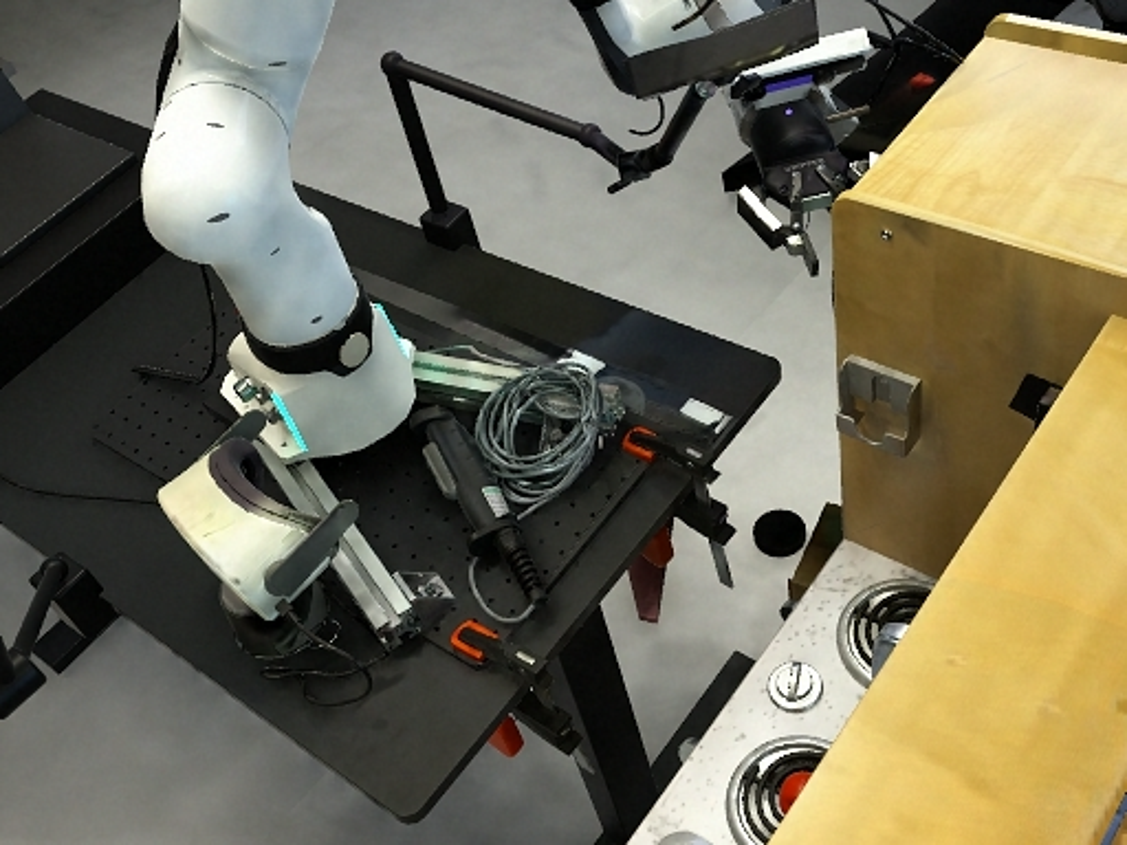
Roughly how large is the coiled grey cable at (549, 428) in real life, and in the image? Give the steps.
Real span ≈ 12.7 cm
Edges: (487, 459), (602, 402)
Span in the image = √((602 − 487)² + (459 − 402)²) = 128 px
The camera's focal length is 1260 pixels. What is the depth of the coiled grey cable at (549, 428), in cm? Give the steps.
Depth = focal length × real span / span in the image = 1260 × 12.7 / 128 = 125.0 cm
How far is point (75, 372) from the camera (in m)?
1.520
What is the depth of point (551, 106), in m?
2.964
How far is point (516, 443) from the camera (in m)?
1.291
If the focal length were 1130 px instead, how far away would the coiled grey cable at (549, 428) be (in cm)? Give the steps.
Depth = focal length × real span / span in the image = 1130 × 12.7 / 128 = 112.1 cm
